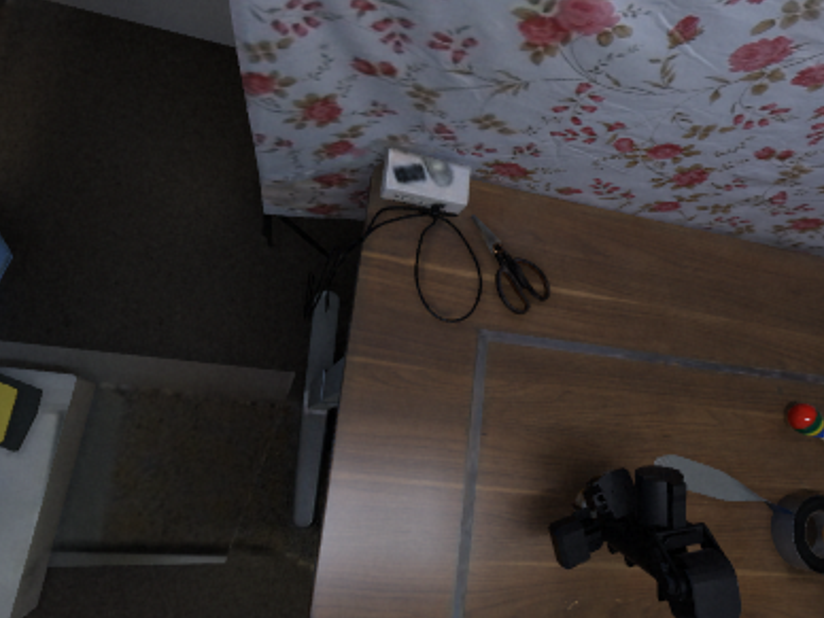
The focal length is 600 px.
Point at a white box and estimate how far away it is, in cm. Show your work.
Pixel: (451, 181)
Endpoints: (382, 172), (469, 190)
Apparent span = √((469 - 382)² + (190 - 172)²) = 89 px
Actual span ≈ 14.5 cm
Distance from the camera = focal length · actual span / apparent span = 600 · 14.5 / 89 = 97.8 cm
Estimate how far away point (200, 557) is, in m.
1.556
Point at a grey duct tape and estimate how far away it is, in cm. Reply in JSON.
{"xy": [795, 546], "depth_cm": 103.3}
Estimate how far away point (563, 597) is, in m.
0.941
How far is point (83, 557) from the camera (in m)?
1.480
